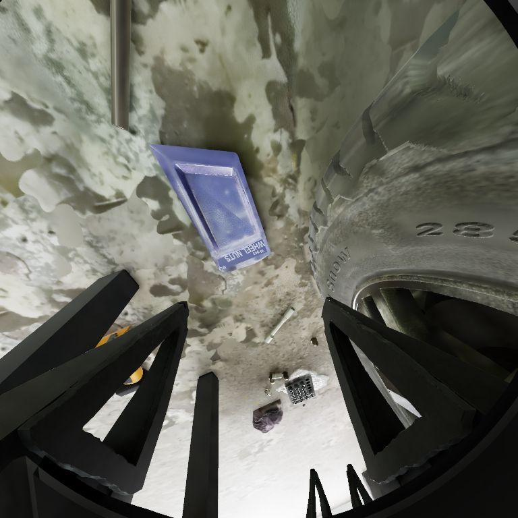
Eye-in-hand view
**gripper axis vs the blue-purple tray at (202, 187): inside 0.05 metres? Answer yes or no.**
No

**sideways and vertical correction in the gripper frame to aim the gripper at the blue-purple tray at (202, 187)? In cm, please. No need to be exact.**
11 centimetres left, 4 centimetres up

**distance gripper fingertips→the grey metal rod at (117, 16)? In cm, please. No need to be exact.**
41 centimetres

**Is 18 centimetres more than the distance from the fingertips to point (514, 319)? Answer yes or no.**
No

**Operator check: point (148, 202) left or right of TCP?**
Left

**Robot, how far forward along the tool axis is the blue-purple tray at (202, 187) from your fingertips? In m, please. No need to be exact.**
0.29 metres

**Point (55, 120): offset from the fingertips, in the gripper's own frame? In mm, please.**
309 millimetres left, 141 millimetres up, 262 millimetres forward

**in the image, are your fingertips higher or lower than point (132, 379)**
Higher

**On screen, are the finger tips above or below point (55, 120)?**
Below

